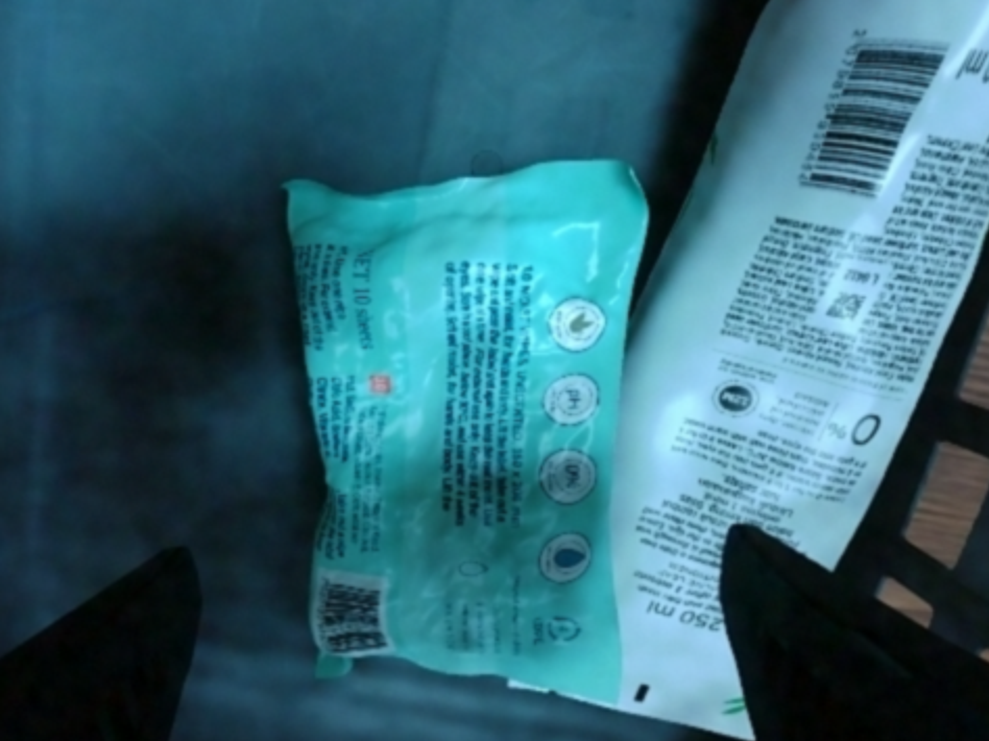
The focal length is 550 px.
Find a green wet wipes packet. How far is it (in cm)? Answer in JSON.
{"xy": [514, 380], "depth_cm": 11.9}
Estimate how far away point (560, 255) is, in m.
0.117
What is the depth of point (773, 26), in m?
0.105
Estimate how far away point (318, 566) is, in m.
0.130
